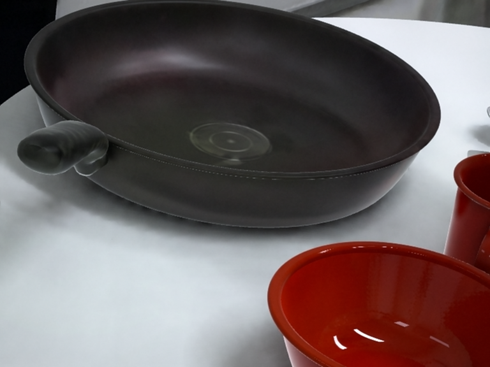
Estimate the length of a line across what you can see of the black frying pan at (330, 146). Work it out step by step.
True size ≈ 30.0 cm
Opposite edges: (28, 81), (427, 144)
Size in pixels = sqrt((427 - 28)^2 + (144 - 81)^2) = 404 px
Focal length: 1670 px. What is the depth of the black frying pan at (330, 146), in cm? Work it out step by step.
Distance = focal length * true size / size in pixels = 1670 * 30.0 / 404 = 124.0 cm
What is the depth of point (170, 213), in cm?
117.8
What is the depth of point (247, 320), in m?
1.075
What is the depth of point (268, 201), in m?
1.154
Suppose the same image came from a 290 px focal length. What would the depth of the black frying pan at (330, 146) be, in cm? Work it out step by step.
Distance = focal length * true size / size in pixels = 290 * 30.0 / 404 = 21.5 cm
